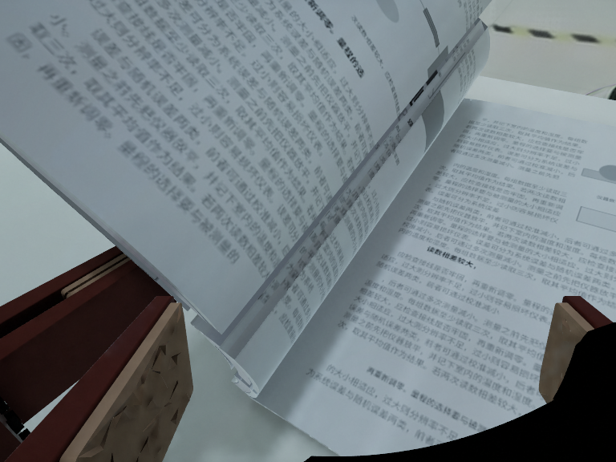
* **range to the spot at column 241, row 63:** 14.2 centimeters
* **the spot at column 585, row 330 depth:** 7.4 centimeters
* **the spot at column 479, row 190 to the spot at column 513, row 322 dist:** 9.0 centimeters
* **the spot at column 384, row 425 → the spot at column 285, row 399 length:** 4.5 centimeters
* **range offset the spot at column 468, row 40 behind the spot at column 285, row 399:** 7.1 centimeters
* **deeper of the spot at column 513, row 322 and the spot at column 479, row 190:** The spot at column 479, row 190
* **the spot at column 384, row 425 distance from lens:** 17.9 centimeters
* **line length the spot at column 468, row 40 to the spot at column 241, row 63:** 18.7 centimeters
